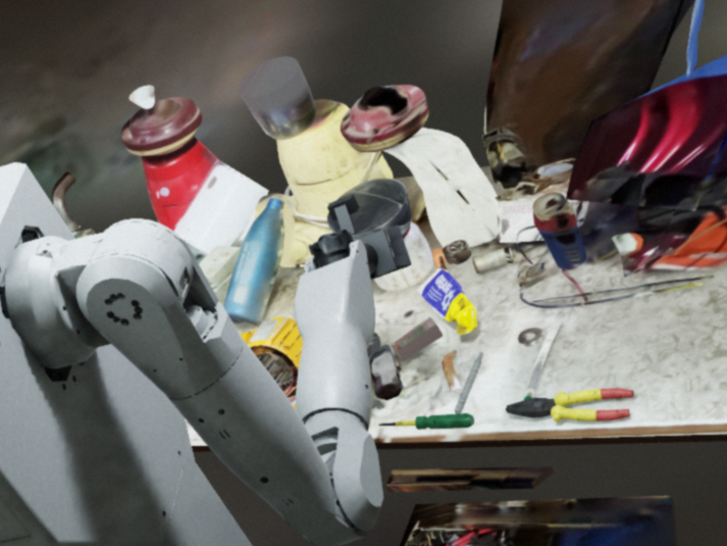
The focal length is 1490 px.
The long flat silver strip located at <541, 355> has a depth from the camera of 2.49 metres.
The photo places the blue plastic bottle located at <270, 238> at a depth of 2.88 metres.
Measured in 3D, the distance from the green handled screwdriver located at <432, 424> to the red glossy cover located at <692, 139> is 0.66 metres.
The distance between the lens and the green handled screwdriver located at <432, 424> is 2.46 metres.
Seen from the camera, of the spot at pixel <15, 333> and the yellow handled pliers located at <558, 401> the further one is the yellow handled pliers located at <558, 401>.
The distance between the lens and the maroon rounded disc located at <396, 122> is 2.65 metres.
